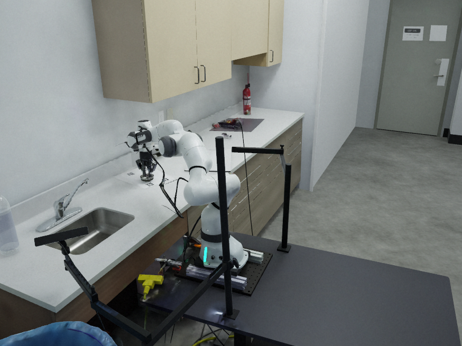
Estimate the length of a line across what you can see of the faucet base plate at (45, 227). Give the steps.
True span ≈ 25.0 cm
Edges: (37, 231), (80, 207)
Span in pixels = √((80 - 37)² + (231 - 207)²) = 49 px
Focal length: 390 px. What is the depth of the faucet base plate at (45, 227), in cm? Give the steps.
Distance = focal length × true span / span in pixels = 390 × 25.0 / 49 = 199.0 cm
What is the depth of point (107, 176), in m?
2.364
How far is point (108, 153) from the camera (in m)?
2.356
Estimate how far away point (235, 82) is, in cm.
381.7
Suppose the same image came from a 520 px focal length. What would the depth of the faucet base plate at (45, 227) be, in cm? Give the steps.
Distance = focal length × true span / span in pixels = 520 × 25.0 / 49 = 265.3 cm
